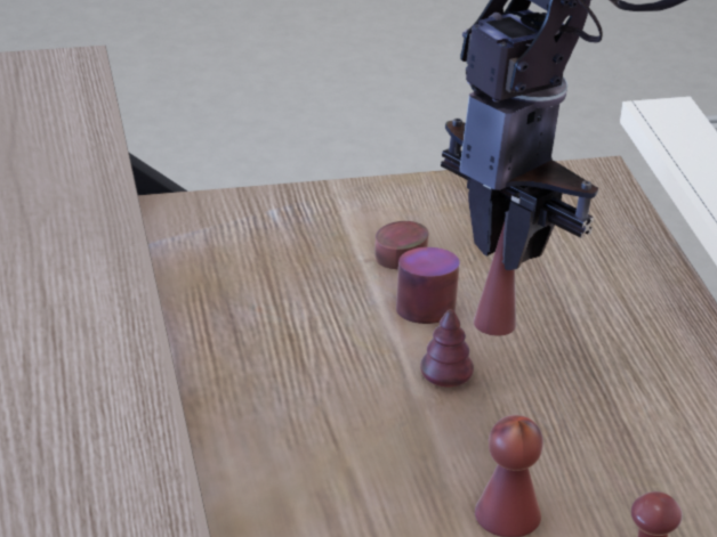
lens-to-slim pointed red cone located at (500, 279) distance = 39.9 inches
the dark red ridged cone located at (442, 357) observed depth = 45.4 inches
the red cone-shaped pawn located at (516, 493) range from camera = 40.9 inches
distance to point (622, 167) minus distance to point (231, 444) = 11.4 inches
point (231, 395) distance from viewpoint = 45.2 inches
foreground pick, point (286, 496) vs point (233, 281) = point (286, 496)
